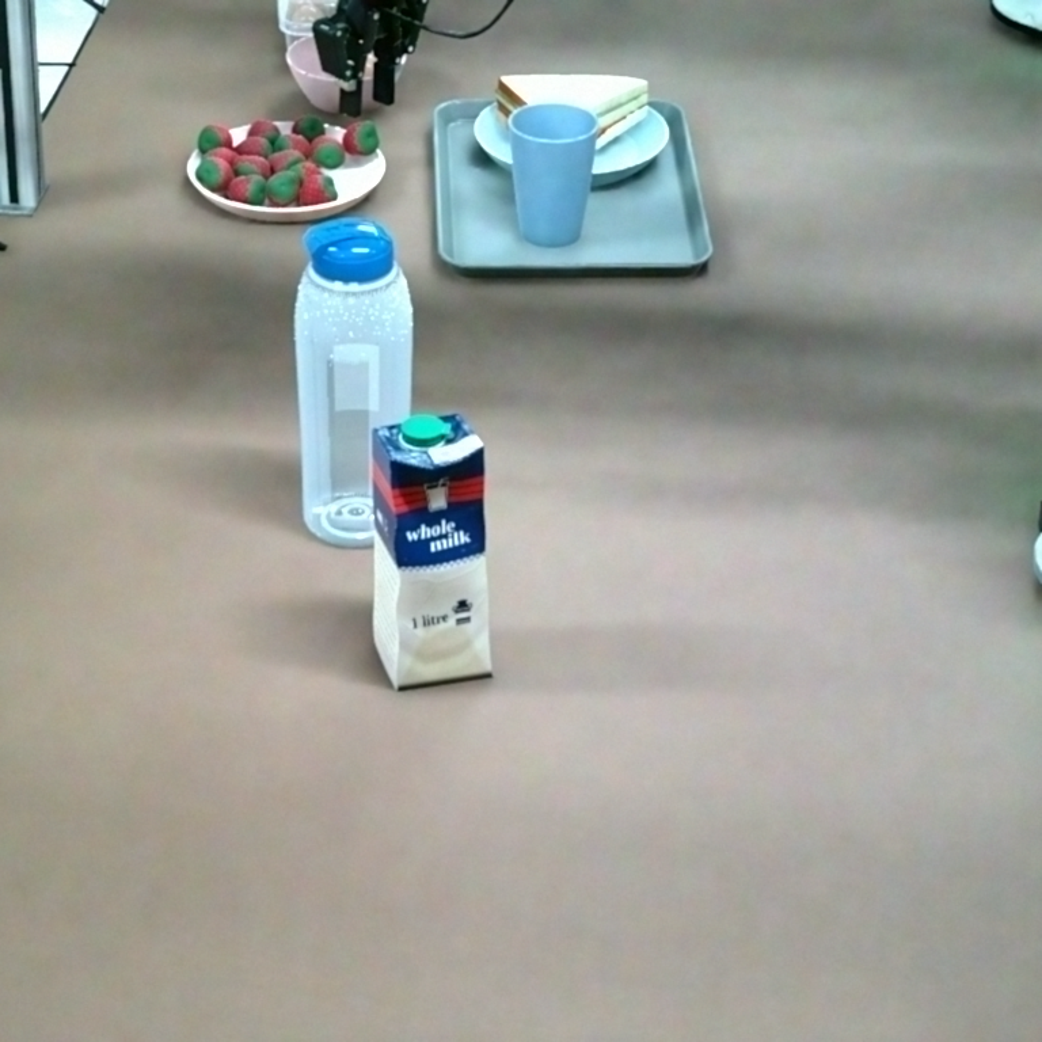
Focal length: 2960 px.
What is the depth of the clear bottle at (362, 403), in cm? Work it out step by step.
Real size ≈ 8.5 cm
Edge pixels: (298, 403), (411, 403)
Size in the image = 411 - 298 = 113 px
Depth = focal length · real size / size in the image = 2960 · 8.5 / 113 = 222.7 cm
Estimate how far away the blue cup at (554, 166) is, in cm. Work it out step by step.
Real size ≈ 13.2 cm
Edge pixels: (554, 102), (554, 248)
Size in the image = 248 - 102 = 146 px
Depth = focal length · real size / size in the image = 2960 · 13.2 / 146 = 267.6 cm
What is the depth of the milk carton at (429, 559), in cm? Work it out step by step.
Real size ≈ 20.2 cm
Edge pixels: (424, 415), (434, 686)
Size in the image = √((434 - 424)² + (686 - 415)²) = 271 px
Depth = focal length · real size / size in the image = 2960 · 20.2 / 271 = 220.6 cm
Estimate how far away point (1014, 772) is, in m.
2.069
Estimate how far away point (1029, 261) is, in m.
2.698
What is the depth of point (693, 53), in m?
3.062
